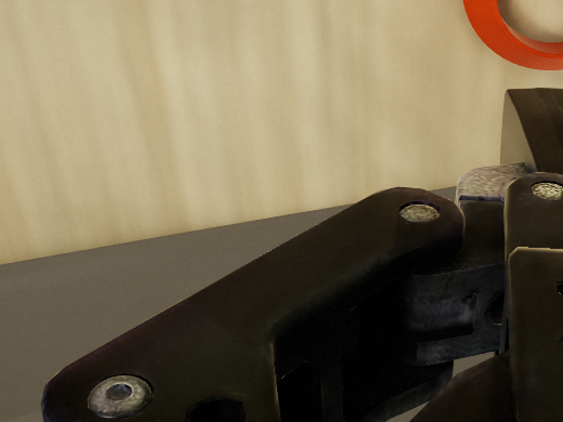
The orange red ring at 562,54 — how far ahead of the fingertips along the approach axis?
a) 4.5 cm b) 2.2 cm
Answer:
a)
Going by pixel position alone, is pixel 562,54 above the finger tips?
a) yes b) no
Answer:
a)
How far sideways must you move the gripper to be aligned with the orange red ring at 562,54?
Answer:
1.4 cm to the right
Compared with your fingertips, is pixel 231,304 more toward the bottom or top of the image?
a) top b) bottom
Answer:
b)
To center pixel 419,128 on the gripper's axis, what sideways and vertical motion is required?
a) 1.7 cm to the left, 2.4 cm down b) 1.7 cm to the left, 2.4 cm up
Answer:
a)
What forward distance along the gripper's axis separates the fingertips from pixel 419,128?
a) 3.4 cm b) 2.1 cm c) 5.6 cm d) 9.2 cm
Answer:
c)
